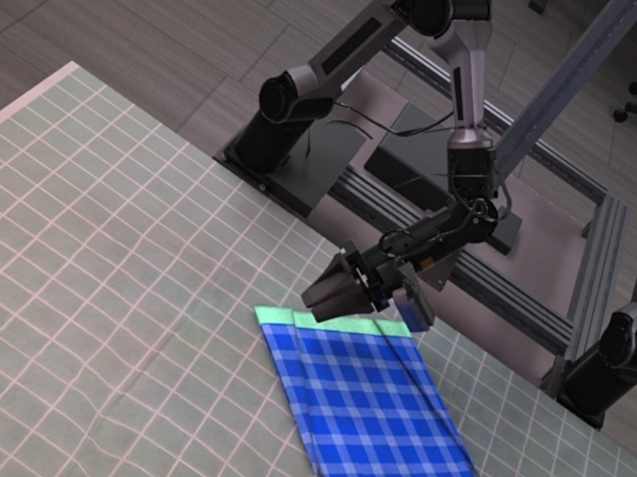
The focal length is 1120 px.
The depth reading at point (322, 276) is 4 feet.
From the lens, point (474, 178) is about 4 feet away.
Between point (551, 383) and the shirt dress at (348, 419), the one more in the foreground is the shirt dress at (348, 419).
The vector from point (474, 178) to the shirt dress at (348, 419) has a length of 1 foot.
